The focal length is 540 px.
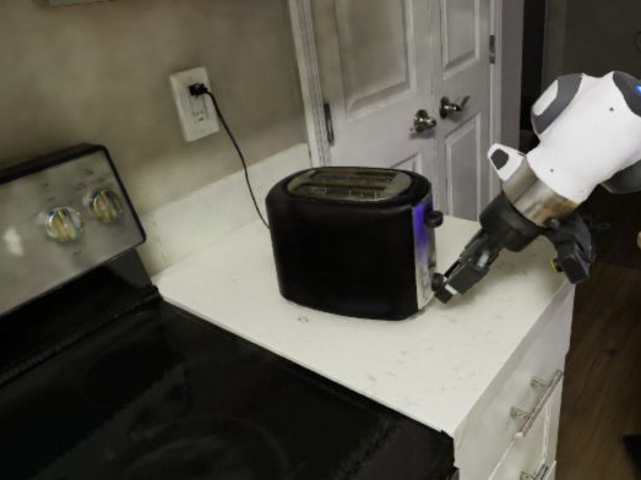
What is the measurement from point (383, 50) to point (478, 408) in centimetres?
103.4

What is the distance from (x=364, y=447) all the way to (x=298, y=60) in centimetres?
87.4

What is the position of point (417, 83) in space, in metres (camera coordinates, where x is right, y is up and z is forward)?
(0.279, 0.449, 1.538)

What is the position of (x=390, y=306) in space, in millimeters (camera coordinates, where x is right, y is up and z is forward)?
(99, -94, 760)

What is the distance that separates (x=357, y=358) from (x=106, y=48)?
0.633 m

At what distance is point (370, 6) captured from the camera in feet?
4.384

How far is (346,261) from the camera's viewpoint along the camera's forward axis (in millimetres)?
750

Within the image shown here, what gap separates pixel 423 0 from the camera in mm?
1467

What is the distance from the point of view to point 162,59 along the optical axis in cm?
96.0

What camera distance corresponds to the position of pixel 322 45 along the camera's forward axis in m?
1.253

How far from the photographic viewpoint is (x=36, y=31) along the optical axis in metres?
0.801

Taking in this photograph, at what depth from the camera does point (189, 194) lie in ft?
3.474

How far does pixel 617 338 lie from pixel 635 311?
0.208 m

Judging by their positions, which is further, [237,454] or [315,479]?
[237,454]

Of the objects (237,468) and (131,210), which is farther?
(131,210)

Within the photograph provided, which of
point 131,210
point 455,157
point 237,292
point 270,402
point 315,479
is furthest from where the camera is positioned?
point 455,157

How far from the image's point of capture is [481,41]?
5.988ft
